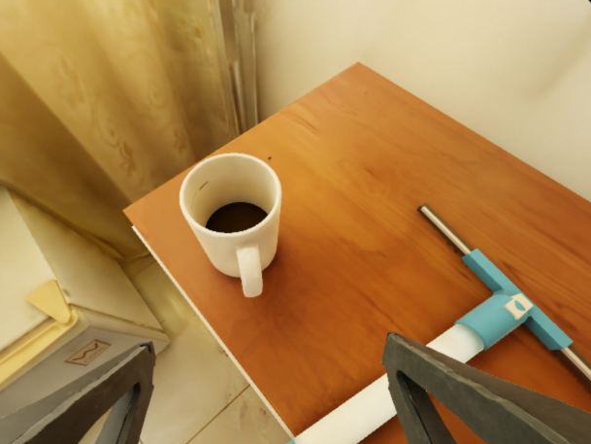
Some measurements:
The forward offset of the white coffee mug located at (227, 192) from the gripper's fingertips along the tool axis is 18.7 cm.
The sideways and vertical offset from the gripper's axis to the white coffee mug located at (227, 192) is 3.5 cm to the left and 2.8 cm up.
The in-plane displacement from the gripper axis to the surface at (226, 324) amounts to 3.8 cm to the left and 9.5 cm down.
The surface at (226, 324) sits 16.8 cm from the gripper's fingertips.
